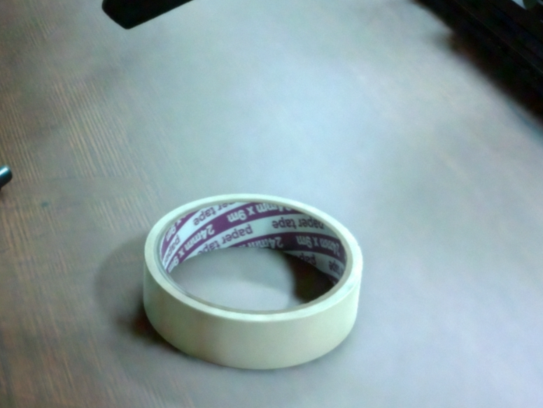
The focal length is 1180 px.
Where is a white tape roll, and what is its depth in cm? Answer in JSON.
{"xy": [225, 223], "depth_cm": 52.3}
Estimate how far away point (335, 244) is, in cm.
50.0
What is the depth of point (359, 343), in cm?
47.6
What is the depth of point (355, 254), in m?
0.486
